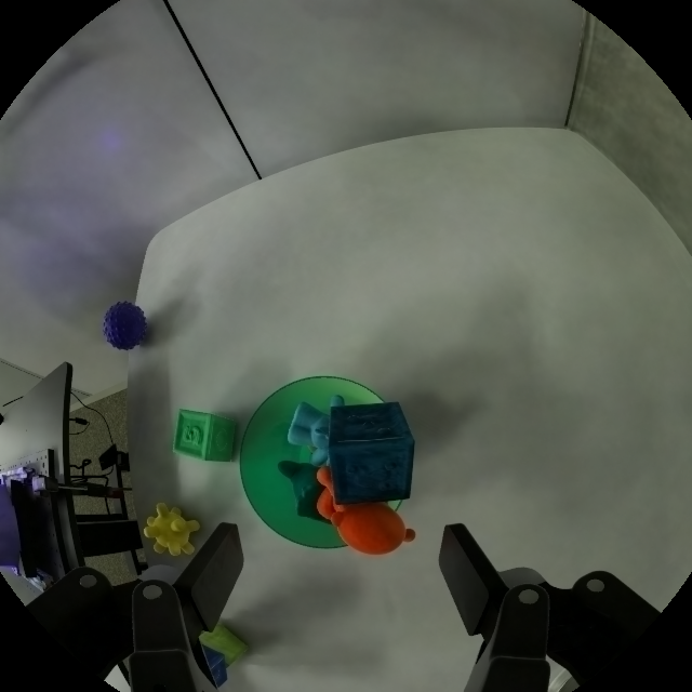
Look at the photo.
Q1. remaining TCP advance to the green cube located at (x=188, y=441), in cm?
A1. 19.4 centimeters more.

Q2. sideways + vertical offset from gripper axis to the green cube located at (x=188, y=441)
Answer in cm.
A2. It's 18.1 centimeters left and 3.5 centimeters down in the gripper's frame.

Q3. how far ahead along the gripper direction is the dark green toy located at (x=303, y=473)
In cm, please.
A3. Approx. 15.7 centimeters.

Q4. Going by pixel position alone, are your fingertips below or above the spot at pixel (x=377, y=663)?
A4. The fingertips appear above the spot at pixel (x=377, y=663) in the photo.

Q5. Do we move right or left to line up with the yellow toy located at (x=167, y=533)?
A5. Pretty sure it's left.

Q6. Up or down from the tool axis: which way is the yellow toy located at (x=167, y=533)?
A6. In the gripper frame, pointing straight at the yellow toy located at (x=167, y=533) requires the gripper to move down.

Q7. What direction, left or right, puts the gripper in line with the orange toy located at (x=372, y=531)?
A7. Looks like right.

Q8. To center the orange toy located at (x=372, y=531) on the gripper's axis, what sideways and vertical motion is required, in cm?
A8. The in-plane displacement from the gripper axis to the orange toy located at (x=372, y=531) amounts to 1.9 centimeters right and 4.5 centimeters down.

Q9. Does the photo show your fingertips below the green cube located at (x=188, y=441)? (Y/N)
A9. Y.

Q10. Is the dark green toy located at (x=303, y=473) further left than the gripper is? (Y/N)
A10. Y

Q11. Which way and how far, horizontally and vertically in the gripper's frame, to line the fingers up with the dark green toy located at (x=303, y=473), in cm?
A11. To line the gripper up with the dark green toy located at (x=303, y=473) in its own frame, it should move 3.8 centimeters left and 4.4 centimeters down.

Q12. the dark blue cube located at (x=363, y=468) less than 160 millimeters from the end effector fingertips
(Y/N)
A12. Y

